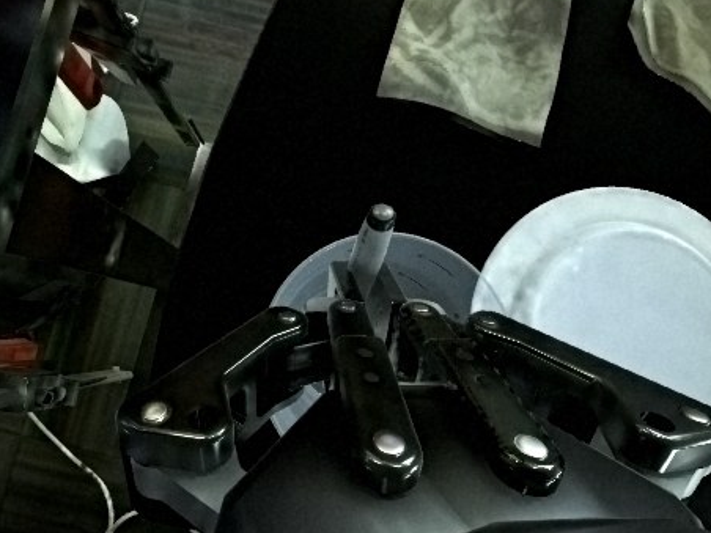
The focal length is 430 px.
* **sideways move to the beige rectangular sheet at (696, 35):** Right 245 mm.
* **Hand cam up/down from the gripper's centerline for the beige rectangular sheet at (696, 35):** Up.
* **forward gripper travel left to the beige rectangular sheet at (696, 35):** 160 mm.
